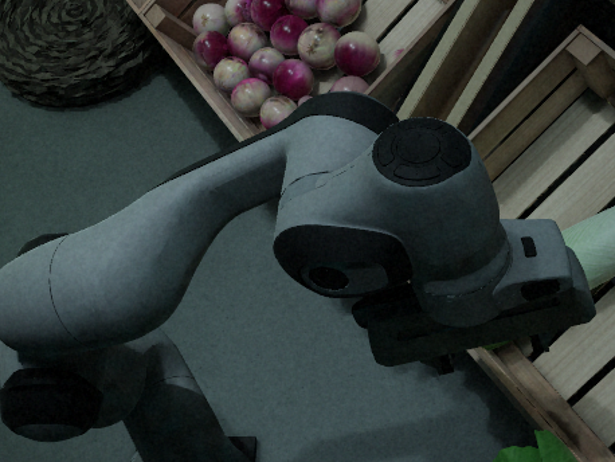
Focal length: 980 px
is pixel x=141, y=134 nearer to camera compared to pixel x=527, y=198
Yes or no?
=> No
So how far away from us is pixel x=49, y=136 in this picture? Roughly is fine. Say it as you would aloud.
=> Two hundred eleven centimetres
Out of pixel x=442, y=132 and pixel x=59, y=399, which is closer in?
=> Pixel x=442, y=132
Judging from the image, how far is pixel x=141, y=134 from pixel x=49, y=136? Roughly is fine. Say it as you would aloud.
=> Twenty-one centimetres
